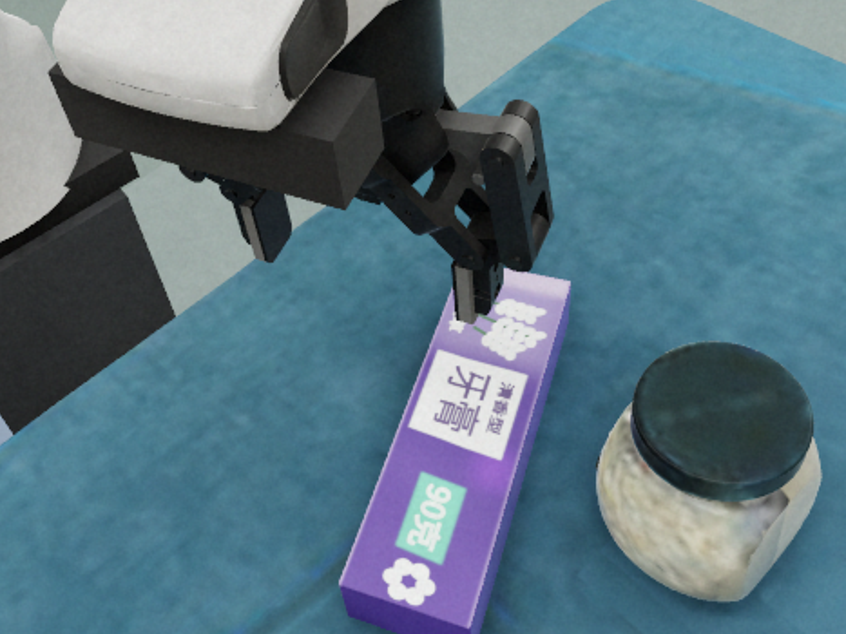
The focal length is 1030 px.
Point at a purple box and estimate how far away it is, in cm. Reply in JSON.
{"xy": [464, 377], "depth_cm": 50.1}
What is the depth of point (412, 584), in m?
0.435
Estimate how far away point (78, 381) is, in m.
0.741
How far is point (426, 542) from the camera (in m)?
0.447
